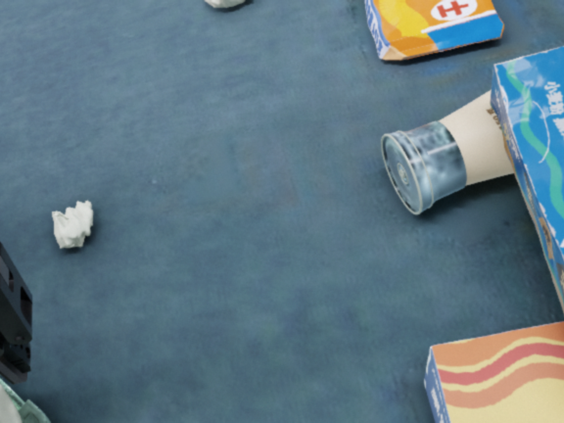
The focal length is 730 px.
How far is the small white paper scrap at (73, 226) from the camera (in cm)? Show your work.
Real size ≈ 2.9 cm
Opposite edges: (71, 207), (76, 246)
Apparent size = √((76 - 71)² + (246 - 207)²) = 39 px
Distance from the camera = focal length · real size / apparent size = 730 · 2.9 / 39 = 54.3 cm
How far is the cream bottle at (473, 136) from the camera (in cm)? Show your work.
Real size ≈ 5.1 cm
Opposite edges: (464, 105), (486, 179)
Apparent size = √((486 - 464)² + (179 - 105)²) = 77 px
Distance from the camera = focal length · real size / apparent size = 730 · 5.1 / 77 = 48.4 cm
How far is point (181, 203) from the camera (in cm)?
54.3
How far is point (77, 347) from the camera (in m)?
0.491
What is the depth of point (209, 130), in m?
0.579
